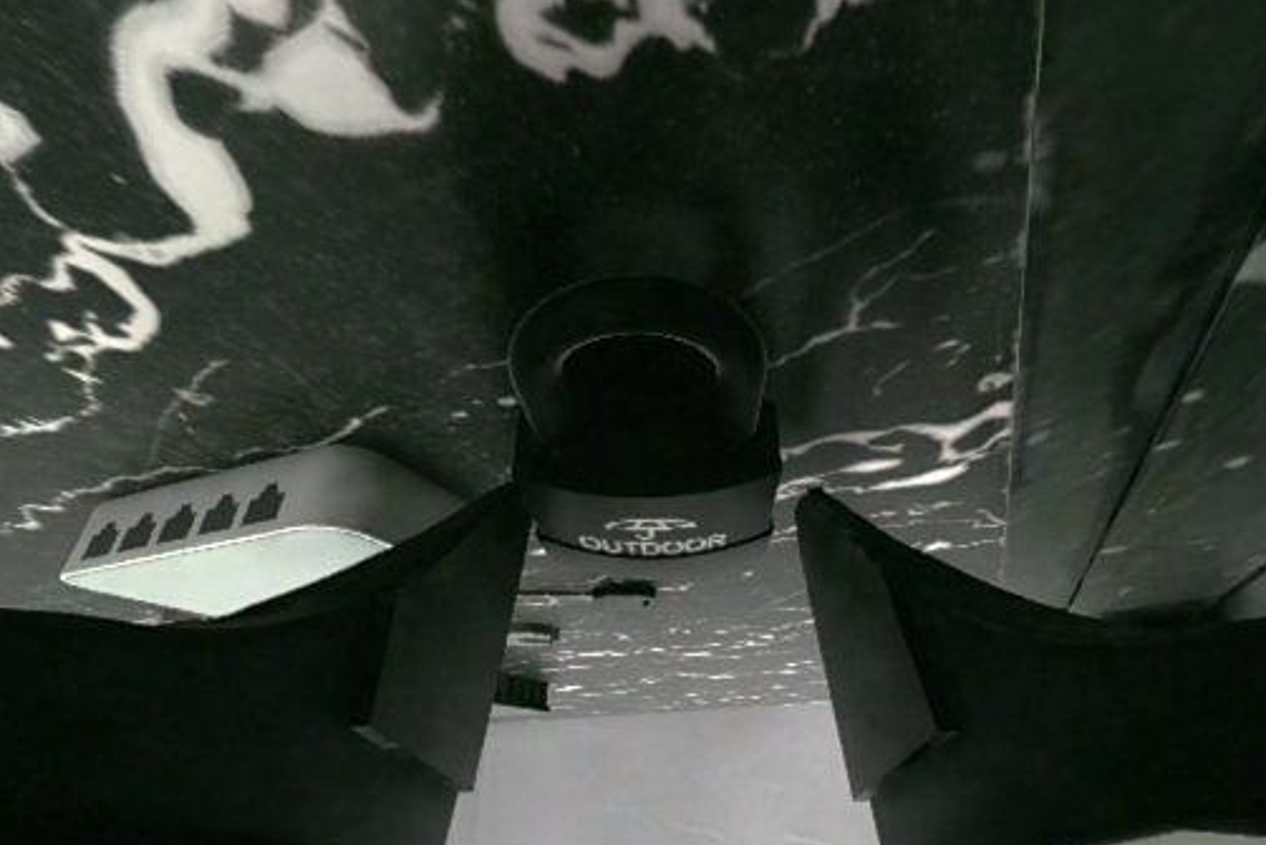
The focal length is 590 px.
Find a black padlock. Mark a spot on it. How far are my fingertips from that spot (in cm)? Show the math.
Where the fingertips would meet: at (660, 480), depth ≈ 14.4 cm
Black padlock: at (659, 508), depth ≈ 11.5 cm
Ahead = object depth - fingertip depth = 11.5 - 14.4 = -2.9 cm
Right of the fingertips ≈ 0.1 cm
Down from the fingertips ≈ 0.3 cm
Total distance = √(ahead² + right² + down²) = √((-2.9)² + 0.1² + 0.3²) = 2.9 cm
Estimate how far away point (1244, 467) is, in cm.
17.6
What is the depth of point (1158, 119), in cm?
8.4
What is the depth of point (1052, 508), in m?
0.208
